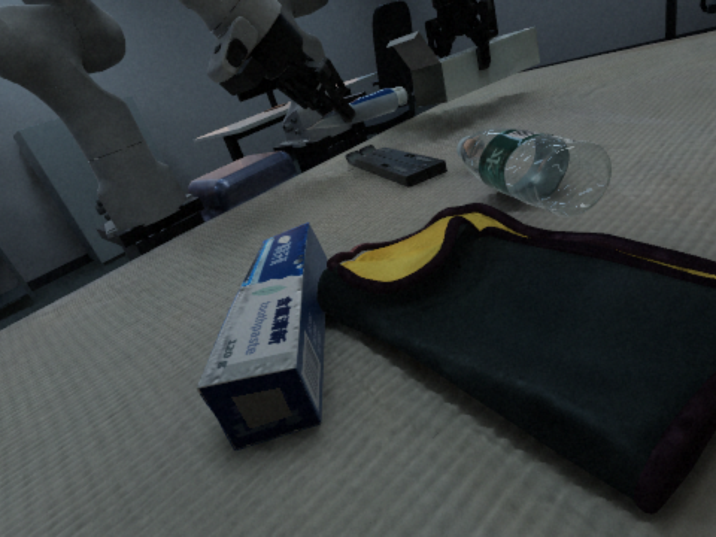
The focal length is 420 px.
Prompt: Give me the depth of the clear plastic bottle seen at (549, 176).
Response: 13.3in

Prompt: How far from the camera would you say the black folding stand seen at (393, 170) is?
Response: 23.7in

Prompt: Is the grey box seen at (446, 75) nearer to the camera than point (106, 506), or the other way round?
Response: point (106, 506)

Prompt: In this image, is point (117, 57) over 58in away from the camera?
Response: no

